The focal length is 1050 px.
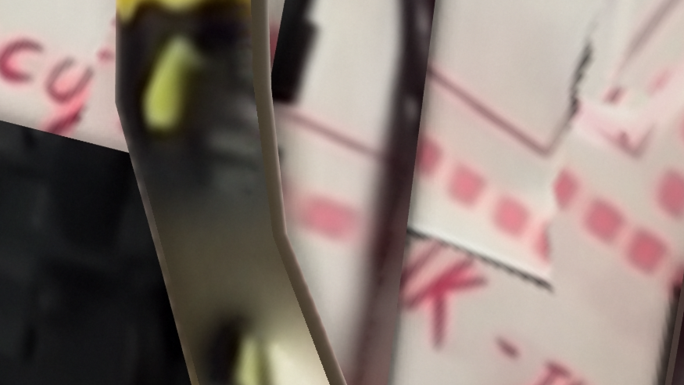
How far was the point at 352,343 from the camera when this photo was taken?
12.1 cm

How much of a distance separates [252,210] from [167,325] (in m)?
0.040

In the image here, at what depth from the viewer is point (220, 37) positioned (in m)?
0.085

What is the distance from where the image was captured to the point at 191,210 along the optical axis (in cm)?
8.4

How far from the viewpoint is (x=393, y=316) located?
4.81 inches

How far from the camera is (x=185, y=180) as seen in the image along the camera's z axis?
3.32 inches

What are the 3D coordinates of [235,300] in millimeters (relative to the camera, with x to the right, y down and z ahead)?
(-9, 9, 84)

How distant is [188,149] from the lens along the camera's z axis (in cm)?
8.4

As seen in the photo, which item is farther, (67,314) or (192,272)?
(67,314)

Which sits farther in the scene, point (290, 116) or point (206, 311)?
point (290, 116)

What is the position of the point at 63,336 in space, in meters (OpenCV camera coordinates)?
(-0.033, 0.017, 0.122)

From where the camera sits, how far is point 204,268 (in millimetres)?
84

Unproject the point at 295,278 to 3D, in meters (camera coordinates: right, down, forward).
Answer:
(-0.004, 0.007, 0.087)

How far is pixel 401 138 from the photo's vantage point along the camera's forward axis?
0.399ft

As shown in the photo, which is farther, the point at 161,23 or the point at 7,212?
the point at 7,212

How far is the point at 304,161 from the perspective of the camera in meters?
0.120
